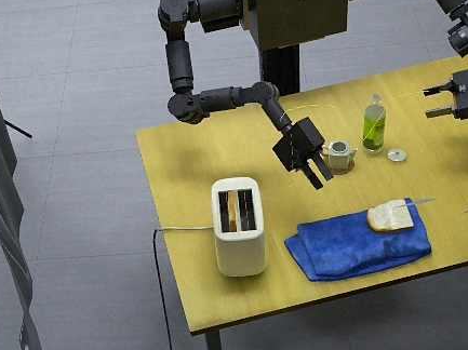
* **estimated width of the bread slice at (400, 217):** 0.12 metres
